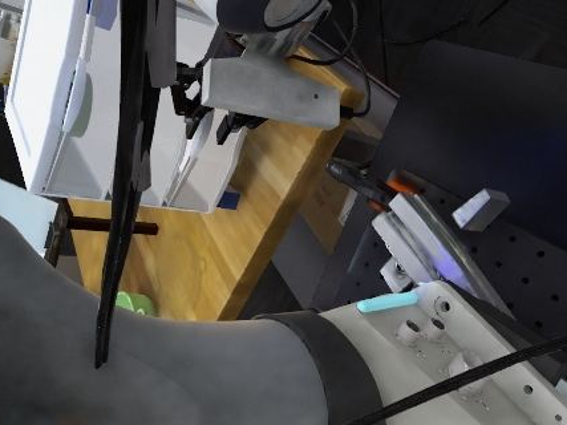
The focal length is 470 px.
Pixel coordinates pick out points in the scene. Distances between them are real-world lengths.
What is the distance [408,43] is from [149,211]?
92.6 cm

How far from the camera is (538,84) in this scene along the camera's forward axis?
403 mm

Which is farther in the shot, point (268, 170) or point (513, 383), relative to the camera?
point (268, 170)

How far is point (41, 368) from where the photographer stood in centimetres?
19.4

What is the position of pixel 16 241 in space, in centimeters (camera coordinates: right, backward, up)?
(-13.0, -22.6, -1.4)

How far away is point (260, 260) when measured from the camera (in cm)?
72.9

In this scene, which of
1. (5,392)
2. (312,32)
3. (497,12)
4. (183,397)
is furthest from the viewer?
(312,32)

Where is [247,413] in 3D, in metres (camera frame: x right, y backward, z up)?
(-0.018, -0.234, -0.101)

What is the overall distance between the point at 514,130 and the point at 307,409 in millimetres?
308

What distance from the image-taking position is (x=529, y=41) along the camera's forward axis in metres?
1.135

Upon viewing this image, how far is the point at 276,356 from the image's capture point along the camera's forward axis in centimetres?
26.6

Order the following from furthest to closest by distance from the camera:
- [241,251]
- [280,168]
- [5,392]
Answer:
[241,251] > [280,168] > [5,392]

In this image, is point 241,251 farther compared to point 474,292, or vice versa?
point 241,251

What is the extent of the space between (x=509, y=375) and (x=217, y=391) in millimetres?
208

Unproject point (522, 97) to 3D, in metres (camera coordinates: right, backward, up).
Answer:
(0.211, -0.413, 0.101)

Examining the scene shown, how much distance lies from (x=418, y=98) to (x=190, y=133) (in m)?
0.270

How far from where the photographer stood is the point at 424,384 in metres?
0.289

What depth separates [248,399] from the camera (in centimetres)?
23.8

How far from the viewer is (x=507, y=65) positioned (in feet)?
1.396

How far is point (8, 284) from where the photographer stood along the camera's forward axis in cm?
20.1

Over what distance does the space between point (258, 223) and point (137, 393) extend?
501mm

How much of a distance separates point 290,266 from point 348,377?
1383 mm

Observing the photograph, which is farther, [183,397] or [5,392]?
[183,397]
